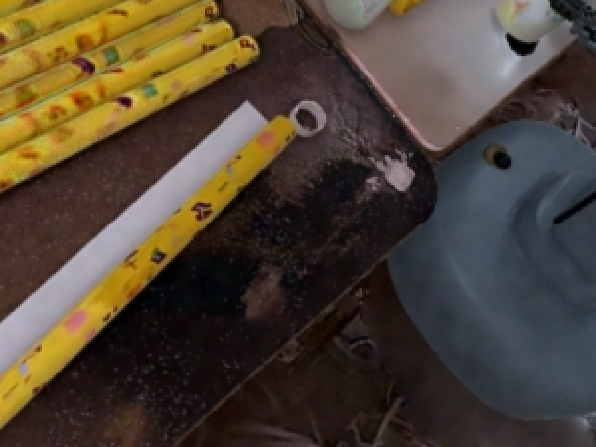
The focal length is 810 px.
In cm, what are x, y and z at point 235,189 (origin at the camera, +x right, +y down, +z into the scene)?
(-6.1, -3.3, 77.9)

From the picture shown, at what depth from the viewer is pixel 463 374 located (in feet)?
5.472

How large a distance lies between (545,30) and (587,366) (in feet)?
2.825

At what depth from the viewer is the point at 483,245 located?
1578 mm

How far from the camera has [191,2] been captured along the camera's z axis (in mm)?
809

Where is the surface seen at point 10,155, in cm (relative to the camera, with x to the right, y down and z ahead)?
(-25.2, -5.9, 68.7)

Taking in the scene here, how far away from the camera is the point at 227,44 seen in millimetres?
828

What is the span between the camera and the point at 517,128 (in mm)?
1736

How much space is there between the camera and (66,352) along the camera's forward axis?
66.0 centimetres

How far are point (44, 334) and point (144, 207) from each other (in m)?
0.150

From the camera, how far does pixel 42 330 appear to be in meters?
0.680

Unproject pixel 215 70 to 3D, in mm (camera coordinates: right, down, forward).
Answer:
(-84, -156, 809)

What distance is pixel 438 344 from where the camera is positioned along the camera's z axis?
1670 millimetres

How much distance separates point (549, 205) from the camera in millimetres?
1575
